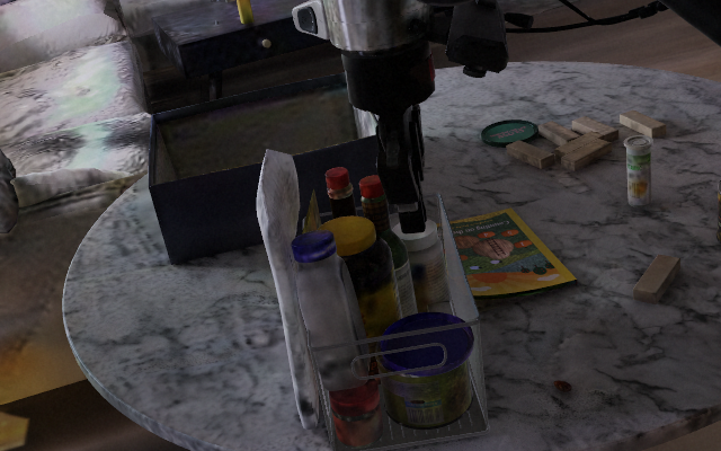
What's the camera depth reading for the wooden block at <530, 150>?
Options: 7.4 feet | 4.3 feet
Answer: 4.3 feet
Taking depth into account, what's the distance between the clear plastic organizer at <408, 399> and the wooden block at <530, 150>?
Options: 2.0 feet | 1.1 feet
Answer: 2.0 feet
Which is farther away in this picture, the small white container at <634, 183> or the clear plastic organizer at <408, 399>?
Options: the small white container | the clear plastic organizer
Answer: the small white container
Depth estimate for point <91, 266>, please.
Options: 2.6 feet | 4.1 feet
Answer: 4.1 feet
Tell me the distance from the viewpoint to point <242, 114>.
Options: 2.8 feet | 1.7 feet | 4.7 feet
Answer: 4.7 feet
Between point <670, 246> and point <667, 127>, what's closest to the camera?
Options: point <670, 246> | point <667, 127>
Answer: point <670, 246>
